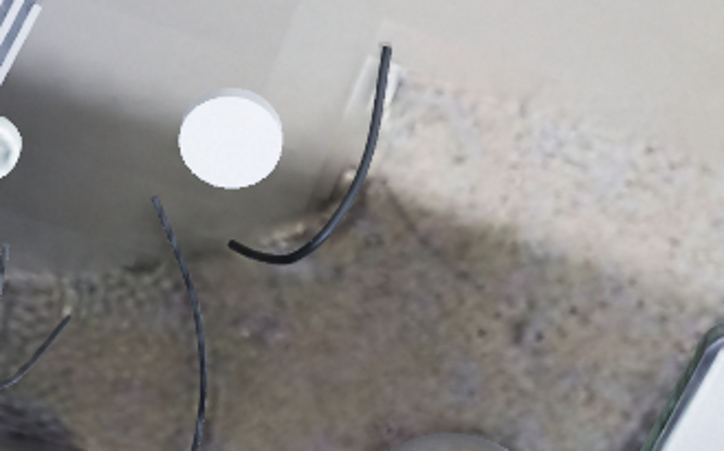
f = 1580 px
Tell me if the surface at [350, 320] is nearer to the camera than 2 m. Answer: Yes.
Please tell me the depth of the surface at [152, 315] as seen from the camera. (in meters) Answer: 1.3
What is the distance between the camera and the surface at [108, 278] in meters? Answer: 1.3
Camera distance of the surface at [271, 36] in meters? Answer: 1.2
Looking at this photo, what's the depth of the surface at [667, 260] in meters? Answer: 1.3
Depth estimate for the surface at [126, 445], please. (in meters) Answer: 1.4
